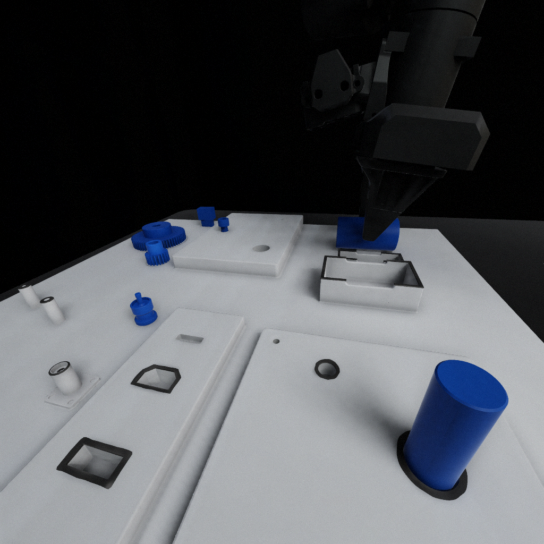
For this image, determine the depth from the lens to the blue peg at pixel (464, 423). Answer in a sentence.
From where the picture was taken, the blue peg at pixel (464, 423) is about 6.5 centimeters away.
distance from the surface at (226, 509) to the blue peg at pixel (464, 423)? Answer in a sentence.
The actual distance between the surface at (226, 509) and the blue peg at pixel (464, 423) is close to 7.5 centimeters.
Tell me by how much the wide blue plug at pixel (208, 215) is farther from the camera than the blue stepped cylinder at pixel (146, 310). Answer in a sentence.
Measured from the camera, the wide blue plug at pixel (208, 215) sits behind the blue stepped cylinder at pixel (146, 310) by 17.8 centimeters.
